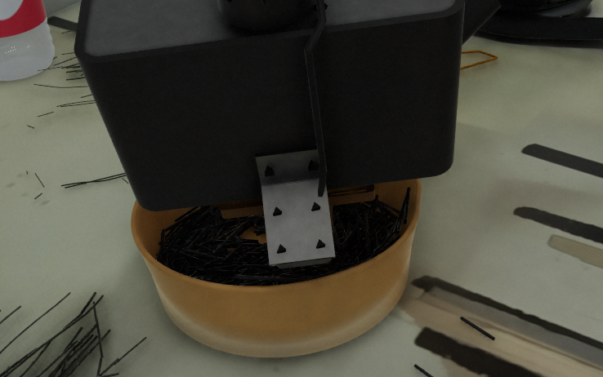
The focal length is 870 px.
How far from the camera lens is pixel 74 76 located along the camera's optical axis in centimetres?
68.5

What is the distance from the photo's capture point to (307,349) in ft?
1.331

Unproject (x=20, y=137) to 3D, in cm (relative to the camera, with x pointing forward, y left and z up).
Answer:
(60.8, 19.6, 3.6)

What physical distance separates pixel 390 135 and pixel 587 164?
0.724ft

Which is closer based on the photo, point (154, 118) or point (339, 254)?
point (154, 118)

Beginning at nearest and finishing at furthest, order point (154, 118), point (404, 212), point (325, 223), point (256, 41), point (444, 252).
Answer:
point (256, 41)
point (154, 118)
point (325, 223)
point (404, 212)
point (444, 252)

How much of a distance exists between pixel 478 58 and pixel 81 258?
338 millimetres

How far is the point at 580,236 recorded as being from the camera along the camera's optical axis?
0.467 meters

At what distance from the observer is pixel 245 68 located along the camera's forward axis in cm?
31.9

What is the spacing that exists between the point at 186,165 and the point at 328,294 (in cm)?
8.7

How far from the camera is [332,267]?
1.426 feet

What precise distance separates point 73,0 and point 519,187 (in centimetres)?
49.2

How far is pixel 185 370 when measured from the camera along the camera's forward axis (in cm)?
40.6

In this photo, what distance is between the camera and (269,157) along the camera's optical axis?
352 millimetres

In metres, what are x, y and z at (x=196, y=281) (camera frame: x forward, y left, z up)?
(0.385, 0.046, -0.041)

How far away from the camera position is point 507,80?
0.624m

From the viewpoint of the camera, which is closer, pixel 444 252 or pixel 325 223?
pixel 325 223

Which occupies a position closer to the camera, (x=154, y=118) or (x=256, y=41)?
(x=256, y=41)

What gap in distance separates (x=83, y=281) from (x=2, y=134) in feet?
0.641

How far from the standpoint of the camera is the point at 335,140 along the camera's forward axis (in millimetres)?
352

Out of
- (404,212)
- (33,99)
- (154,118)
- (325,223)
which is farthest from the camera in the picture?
(33,99)

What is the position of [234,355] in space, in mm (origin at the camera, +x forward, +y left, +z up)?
(412, 32, -79)

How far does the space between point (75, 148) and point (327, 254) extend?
0.292 meters
